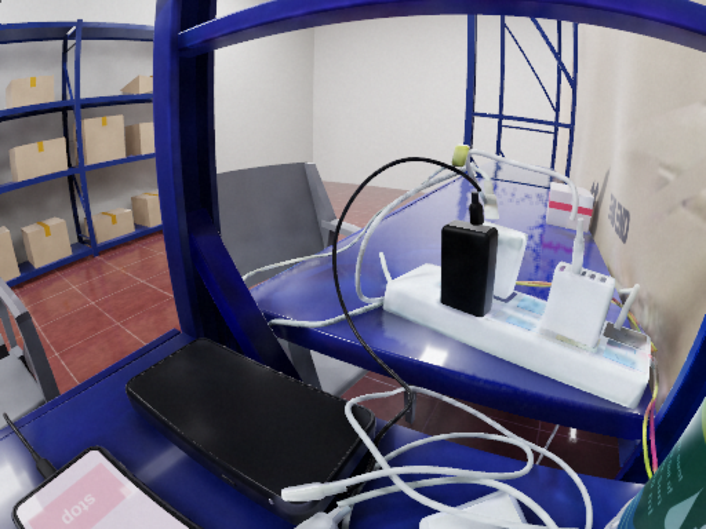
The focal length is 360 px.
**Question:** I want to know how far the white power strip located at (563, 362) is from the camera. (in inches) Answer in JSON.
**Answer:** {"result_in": 8.5}

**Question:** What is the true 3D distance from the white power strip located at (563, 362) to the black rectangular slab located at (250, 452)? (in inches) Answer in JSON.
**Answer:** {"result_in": 8.1}

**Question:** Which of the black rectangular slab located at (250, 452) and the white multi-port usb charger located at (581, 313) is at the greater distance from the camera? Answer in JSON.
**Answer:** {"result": "white multi-port usb charger"}

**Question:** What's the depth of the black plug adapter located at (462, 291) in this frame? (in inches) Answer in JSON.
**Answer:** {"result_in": 10.1}

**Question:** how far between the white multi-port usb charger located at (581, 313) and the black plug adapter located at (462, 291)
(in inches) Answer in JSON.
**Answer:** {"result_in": 3.5}

